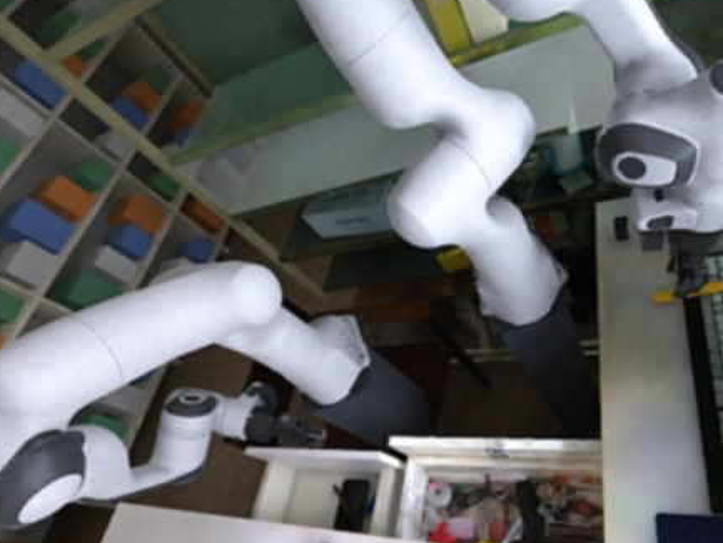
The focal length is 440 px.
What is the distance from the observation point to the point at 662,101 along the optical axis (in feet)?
1.44

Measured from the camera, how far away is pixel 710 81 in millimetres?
398

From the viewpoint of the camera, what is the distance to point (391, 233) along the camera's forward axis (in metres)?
1.30

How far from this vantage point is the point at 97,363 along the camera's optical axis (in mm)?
618

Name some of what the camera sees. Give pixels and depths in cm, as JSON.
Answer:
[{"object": "white desk drawer", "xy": [581, 451], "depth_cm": 65.2}]

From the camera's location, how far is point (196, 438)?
95.5 centimetres

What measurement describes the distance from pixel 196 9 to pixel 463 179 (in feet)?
3.36

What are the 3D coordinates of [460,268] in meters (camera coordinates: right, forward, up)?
(0.338, 1.368, 0.003)

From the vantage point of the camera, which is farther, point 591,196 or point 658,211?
point 591,196

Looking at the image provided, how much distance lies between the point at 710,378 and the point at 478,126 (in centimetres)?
50.6

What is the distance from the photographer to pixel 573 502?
0.70 metres

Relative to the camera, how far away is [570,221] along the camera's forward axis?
123.0 centimetres

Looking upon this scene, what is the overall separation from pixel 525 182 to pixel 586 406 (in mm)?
648

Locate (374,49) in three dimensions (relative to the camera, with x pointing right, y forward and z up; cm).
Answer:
(3.0, 52.0, 23.1)

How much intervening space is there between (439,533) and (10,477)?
680 millimetres

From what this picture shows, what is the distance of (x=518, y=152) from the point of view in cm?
60.6
